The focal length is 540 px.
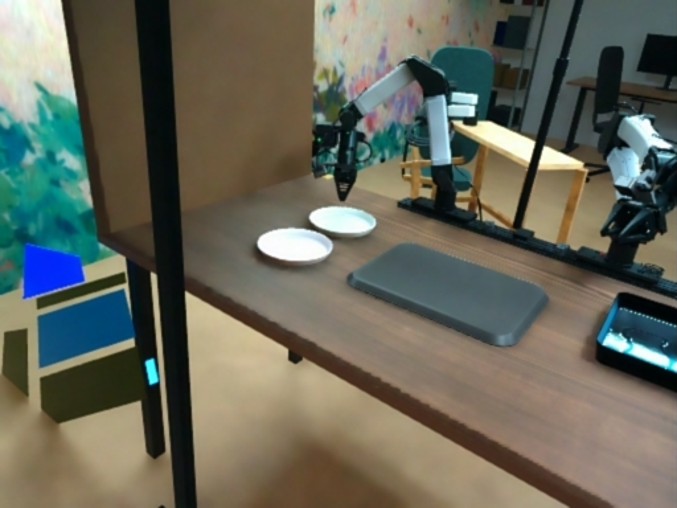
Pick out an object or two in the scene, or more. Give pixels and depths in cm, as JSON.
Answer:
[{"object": "large dark grey tray", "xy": [466, 310], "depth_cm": 113.8}, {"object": "white plate", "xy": [323, 220], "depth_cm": 155.3}]

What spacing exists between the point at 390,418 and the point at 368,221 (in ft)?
2.600

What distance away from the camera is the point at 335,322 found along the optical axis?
3.588ft

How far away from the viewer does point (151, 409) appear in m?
1.622

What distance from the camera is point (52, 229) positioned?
101.62 inches

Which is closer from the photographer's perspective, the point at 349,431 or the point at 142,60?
the point at 142,60

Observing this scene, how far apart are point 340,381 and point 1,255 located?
5.316 ft

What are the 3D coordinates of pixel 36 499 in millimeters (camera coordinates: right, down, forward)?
(-860, 698, 1547)

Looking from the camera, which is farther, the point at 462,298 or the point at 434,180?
the point at 434,180

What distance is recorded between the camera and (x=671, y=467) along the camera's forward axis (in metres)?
0.808

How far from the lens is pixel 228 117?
5.181 ft

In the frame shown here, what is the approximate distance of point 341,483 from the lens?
1677mm

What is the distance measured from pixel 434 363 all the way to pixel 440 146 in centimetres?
75.6

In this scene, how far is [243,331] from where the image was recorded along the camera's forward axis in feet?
7.772

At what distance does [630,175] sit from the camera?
53.43 inches

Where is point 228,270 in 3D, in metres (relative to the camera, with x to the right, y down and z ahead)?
(-0.255, 0.038, 1.255)

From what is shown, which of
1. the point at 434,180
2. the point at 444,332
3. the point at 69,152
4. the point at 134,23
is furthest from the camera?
the point at 69,152

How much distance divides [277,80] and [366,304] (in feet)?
2.869
